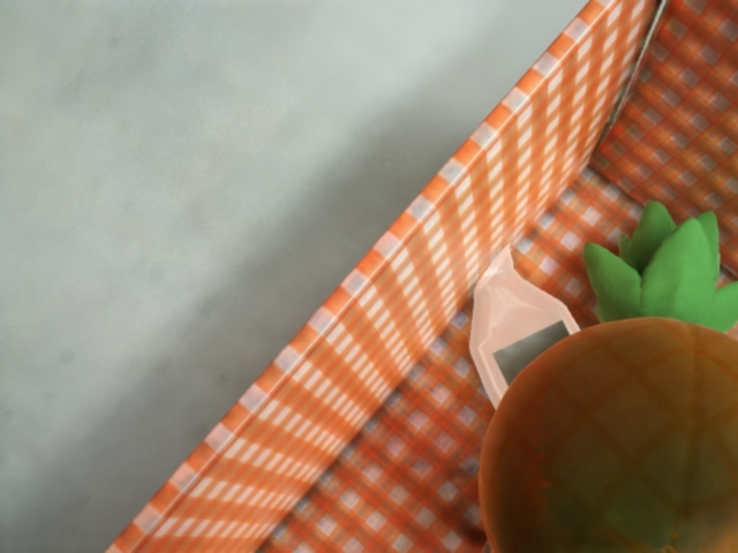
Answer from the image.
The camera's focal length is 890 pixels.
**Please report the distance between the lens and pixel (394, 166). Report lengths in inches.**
Approx. 11.6 inches

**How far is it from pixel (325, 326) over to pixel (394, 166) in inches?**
Approx. 4.7 inches

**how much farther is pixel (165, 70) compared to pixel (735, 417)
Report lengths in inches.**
Approx. 4.7 inches

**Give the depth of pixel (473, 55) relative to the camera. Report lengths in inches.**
Approx. 11.8 inches

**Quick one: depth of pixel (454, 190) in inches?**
Approx. 7.6 inches

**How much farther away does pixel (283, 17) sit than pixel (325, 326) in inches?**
Approx. 4.5 inches

